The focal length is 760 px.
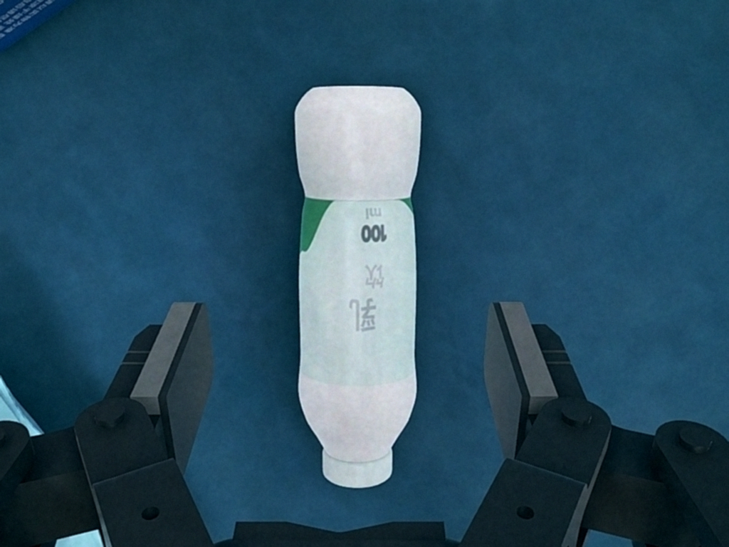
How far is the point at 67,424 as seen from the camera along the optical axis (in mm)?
258

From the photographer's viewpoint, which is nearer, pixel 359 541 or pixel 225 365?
pixel 359 541

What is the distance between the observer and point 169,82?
0.237m

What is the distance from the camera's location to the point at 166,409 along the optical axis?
13.9 cm

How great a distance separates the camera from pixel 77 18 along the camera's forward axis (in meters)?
0.233

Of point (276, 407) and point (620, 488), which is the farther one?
point (276, 407)

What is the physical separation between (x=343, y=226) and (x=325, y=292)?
0.020 m

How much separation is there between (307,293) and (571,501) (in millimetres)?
125

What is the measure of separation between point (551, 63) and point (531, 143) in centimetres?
2.5

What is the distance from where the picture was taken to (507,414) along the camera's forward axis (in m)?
0.151

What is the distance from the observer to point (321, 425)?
0.225 metres

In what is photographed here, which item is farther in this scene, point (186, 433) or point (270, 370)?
point (270, 370)

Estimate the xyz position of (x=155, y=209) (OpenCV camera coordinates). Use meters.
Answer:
(-0.067, -0.021, 0.244)

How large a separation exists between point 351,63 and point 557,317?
0.106 meters

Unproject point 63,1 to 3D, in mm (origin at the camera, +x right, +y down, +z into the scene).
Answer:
(-90, -82, 227)

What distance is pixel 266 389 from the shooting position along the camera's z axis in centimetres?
25.6

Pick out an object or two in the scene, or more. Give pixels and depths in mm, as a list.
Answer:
- white small bottle [367, 142]: 204 mm

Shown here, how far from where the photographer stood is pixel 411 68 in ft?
0.776
